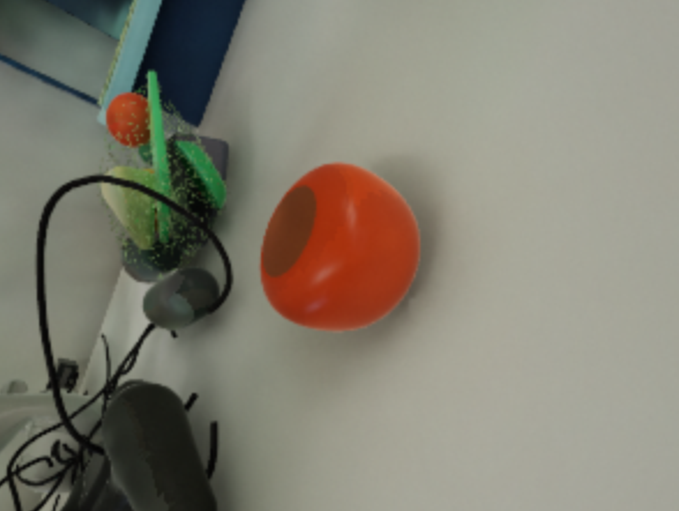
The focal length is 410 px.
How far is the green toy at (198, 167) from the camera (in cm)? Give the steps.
Physical size ≈ 5.0 cm
Endpoints: (181, 141), (223, 205)
Size in the image = √((223 - 181)² + (205 - 141)²) = 77 px
Depth = focal length · physical size / size in the image = 410 · 5.0 / 77 = 26.6 cm
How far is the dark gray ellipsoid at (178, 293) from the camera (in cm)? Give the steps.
Physical size ≈ 3.5 cm
Endpoints: (169, 275), (193, 323)
Size in the image = √((193 - 169)² + (323 - 275)²) = 54 px
Depth = focal length · physical size / size in the image = 410 · 3.5 / 54 = 26.6 cm
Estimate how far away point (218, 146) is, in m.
0.353
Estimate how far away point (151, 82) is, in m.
0.301
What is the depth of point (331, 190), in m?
0.121
